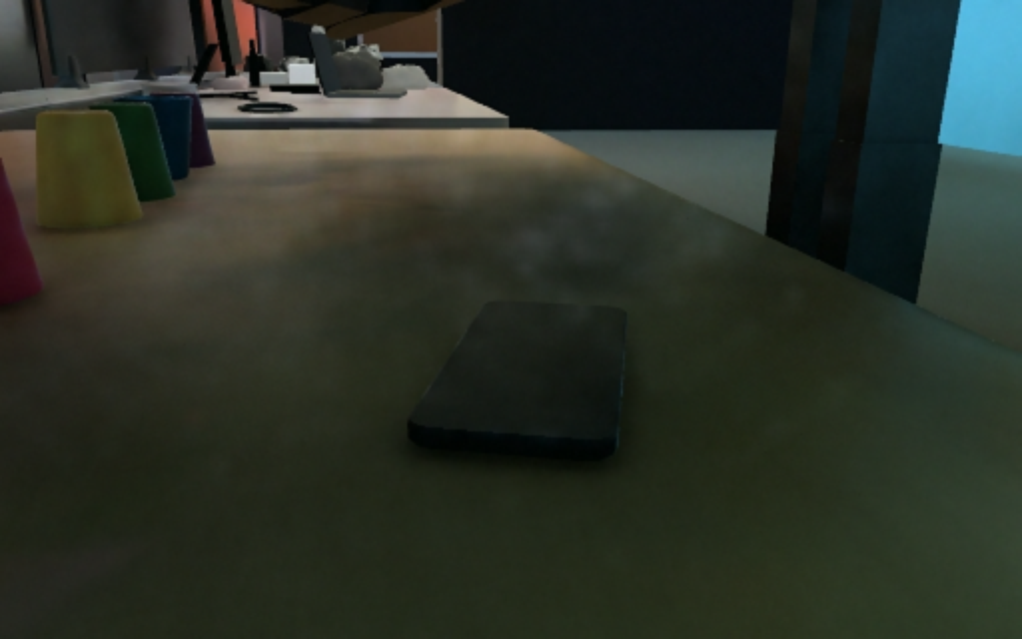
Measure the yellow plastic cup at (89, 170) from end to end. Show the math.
True span ~ 8.7 cm
Edge pixels: (89, 110), (89, 227)
Span in pixels = 227 - 110 = 117 px
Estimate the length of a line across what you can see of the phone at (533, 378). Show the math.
True span ~ 7.2 cm
Edge pixels: (439, 371), (622, 385)
Span in pixels = sqrt((622 - 439)**2 + (385 - 371)**2) = 184 px
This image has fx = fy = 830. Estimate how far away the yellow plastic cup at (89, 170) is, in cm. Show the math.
Depth = focal length * true span / span in pixels = 830 * 8.7 / 117 = 61.7 cm
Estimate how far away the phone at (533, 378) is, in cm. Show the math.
Depth = focal length * true span / span in pixels = 830 * 7.2 / 184 = 32.5 cm
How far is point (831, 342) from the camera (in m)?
0.40
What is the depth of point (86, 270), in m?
0.51
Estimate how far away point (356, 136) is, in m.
1.35
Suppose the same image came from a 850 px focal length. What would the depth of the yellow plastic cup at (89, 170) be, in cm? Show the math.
Depth = focal length * true span / span in pixels = 850 * 8.7 / 117 = 63.2 cm
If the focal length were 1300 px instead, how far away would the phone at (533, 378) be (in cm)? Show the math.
Depth = focal length * true span / span in pixels = 1300 * 7.2 / 184 = 50.9 cm
